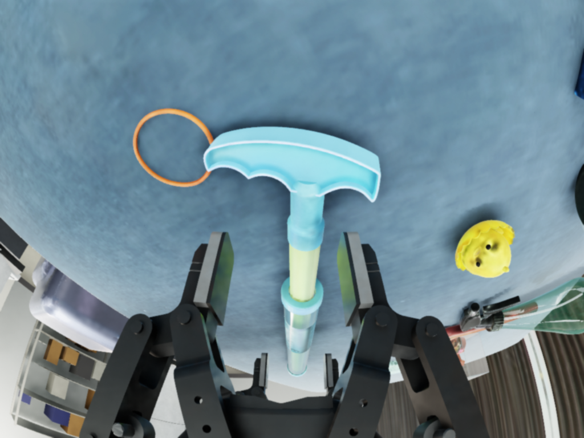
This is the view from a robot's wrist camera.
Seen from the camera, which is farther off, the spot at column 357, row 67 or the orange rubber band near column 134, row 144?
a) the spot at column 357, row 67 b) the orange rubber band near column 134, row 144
b
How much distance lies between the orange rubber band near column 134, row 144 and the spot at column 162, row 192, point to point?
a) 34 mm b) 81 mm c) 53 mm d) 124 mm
a
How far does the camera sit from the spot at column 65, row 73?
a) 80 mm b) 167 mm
a
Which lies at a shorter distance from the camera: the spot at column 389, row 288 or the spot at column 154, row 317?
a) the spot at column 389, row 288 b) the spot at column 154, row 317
b
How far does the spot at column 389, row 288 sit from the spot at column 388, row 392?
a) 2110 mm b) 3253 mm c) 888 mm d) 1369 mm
d
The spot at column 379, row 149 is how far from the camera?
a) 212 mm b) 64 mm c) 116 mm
c
